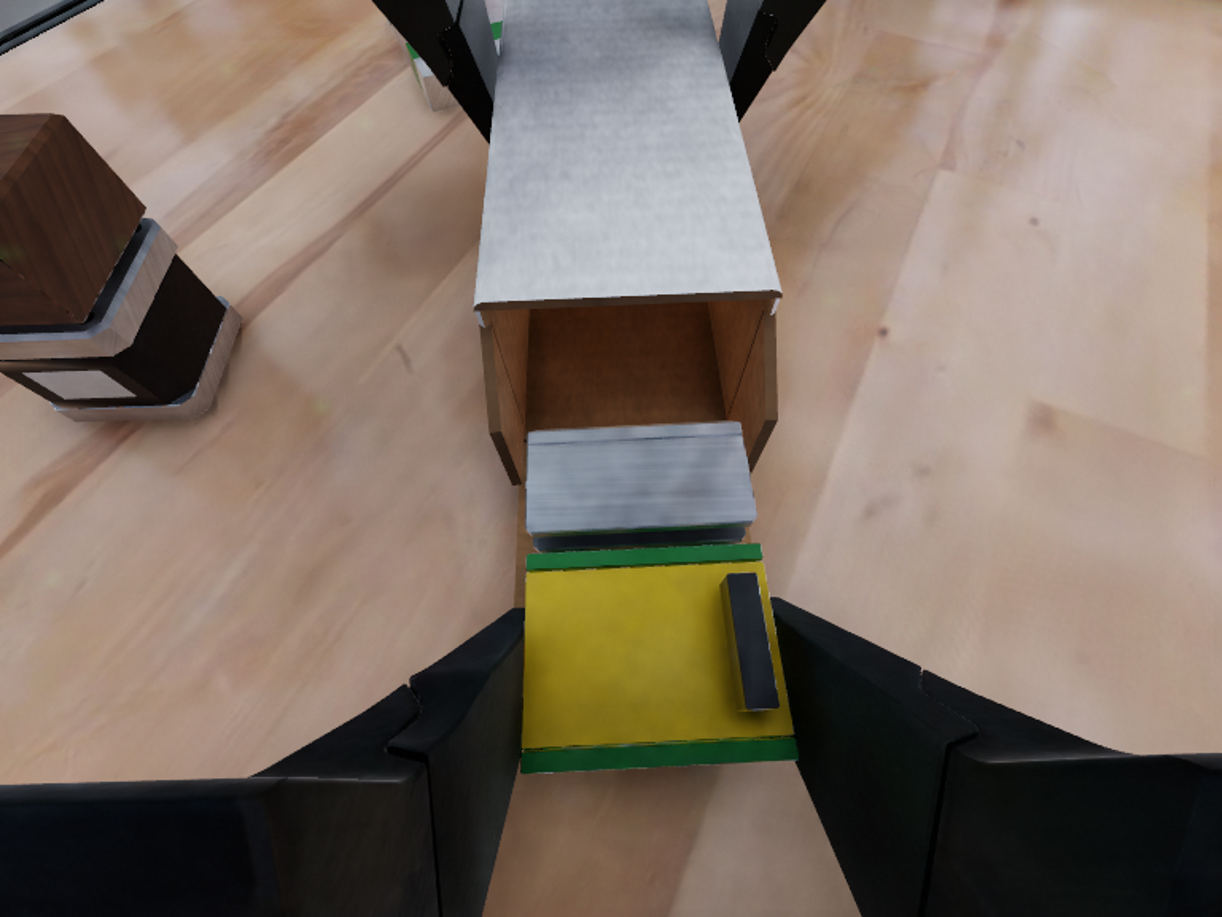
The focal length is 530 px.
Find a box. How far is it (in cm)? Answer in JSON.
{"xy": [702, 663], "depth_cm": 8.7}
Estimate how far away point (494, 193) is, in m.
0.12
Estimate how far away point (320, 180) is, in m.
0.21
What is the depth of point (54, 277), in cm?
11.7
